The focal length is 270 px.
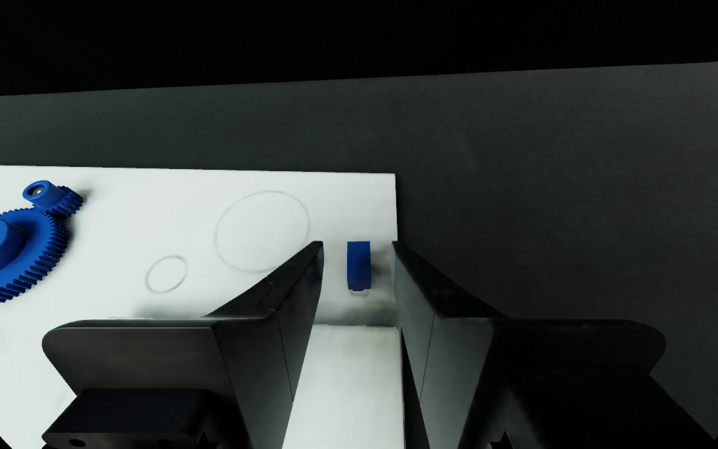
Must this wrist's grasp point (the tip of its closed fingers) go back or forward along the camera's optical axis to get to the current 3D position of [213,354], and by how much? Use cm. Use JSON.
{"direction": "back", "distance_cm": 7.3}

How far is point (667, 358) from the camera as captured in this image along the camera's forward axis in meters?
0.145

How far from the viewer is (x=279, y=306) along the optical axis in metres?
0.068

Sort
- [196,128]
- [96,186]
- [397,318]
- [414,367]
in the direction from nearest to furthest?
1. [414,367]
2. [397,318]
3. [96,186]
4. [196,128]

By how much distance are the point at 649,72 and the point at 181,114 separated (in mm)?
461

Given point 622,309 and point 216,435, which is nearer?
point 216,435

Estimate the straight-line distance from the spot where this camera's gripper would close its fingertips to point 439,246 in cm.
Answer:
8.2

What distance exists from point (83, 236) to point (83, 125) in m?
0.134

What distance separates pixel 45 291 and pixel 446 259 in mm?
241

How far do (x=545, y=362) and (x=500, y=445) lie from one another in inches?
0.62

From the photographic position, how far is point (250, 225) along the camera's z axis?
18.3 centimetres

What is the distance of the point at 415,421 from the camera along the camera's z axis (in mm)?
132

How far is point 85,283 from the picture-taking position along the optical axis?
0.163m

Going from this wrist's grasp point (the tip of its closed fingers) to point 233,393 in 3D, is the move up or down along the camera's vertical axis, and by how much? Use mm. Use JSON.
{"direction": "down", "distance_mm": 19}

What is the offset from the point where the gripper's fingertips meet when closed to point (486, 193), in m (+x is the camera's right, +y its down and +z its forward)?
(0.095, -0.035, 0.084)

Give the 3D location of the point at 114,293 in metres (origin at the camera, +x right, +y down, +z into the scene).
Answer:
(-0.142, 0.040, 0.160)

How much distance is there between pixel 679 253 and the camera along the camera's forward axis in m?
0.176

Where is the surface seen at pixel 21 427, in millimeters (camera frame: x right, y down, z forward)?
(-157, 94, 128)

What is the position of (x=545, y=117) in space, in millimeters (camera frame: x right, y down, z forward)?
(167, -95, 244)

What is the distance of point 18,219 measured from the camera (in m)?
0.175

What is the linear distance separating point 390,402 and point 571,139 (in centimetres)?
24.7

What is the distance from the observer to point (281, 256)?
0.171m

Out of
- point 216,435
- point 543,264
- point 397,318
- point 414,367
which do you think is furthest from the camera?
point 543,264

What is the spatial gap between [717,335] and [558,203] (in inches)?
4.11

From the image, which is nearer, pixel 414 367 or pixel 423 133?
pixel 414 367

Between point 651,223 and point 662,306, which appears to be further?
point 651,223

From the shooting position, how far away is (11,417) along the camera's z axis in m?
0.130
